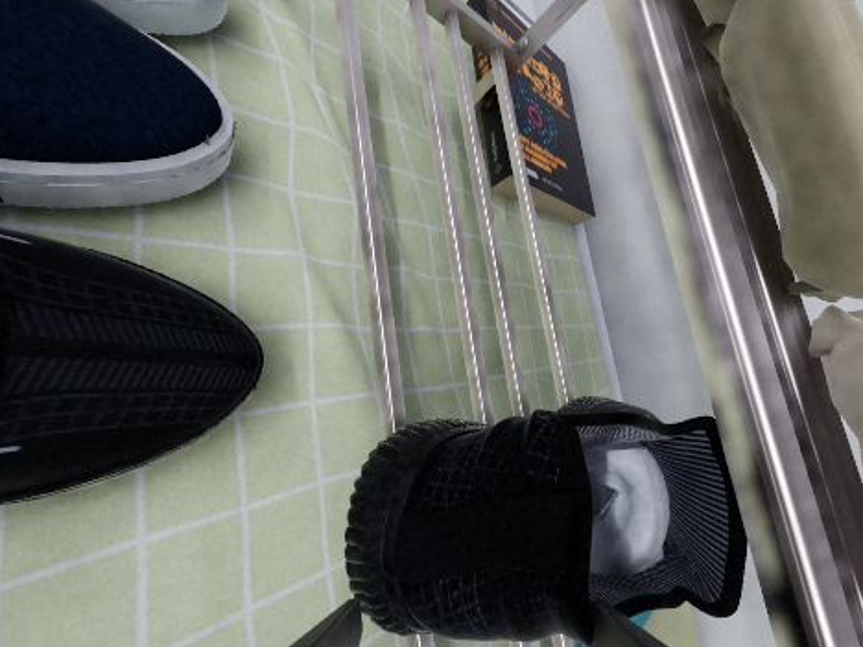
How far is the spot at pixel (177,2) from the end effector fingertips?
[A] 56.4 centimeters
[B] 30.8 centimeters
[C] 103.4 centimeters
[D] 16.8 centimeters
[B]
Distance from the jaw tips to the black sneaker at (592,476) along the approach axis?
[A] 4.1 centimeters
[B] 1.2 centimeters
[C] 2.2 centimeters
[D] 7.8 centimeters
[D]
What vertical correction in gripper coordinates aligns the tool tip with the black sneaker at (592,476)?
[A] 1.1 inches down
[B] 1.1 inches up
[A]
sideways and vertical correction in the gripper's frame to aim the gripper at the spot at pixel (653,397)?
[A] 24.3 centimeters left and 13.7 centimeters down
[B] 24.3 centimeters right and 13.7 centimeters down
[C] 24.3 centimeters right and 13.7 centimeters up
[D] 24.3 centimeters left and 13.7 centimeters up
[B]
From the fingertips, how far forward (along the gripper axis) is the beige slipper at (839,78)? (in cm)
1.3 centimeters.
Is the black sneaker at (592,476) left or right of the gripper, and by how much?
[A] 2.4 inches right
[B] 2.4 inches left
[A]
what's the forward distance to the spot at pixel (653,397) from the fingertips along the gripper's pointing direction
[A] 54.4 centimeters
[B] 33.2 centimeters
[B]
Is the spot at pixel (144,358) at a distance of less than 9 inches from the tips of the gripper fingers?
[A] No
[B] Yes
[B]
